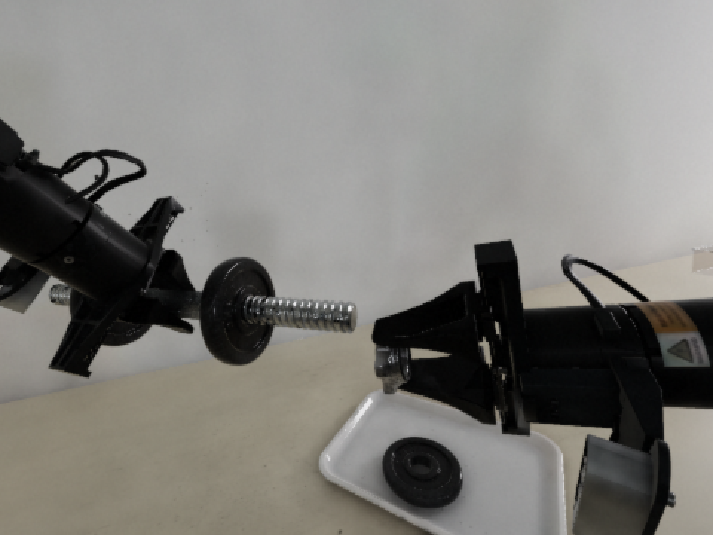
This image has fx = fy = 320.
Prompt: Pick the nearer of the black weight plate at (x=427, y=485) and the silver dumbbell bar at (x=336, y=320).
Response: silver dumbbell bar

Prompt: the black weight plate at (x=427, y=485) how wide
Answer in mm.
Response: 92

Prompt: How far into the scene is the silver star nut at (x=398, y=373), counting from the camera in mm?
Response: 229

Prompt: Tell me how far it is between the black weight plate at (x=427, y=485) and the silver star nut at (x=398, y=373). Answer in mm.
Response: 237

